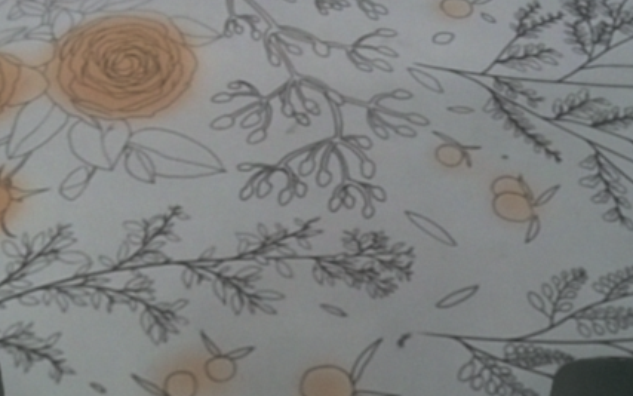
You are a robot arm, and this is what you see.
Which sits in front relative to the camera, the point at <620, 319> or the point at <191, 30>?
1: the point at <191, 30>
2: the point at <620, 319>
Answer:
2
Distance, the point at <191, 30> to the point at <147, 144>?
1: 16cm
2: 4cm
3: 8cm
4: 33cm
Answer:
2
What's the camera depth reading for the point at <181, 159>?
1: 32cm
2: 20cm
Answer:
2
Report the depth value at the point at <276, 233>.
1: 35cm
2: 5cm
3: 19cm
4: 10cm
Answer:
3
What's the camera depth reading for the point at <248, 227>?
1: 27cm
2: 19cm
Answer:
2
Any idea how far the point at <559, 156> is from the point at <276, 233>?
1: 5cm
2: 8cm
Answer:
2
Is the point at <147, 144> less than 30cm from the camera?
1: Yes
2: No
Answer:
1
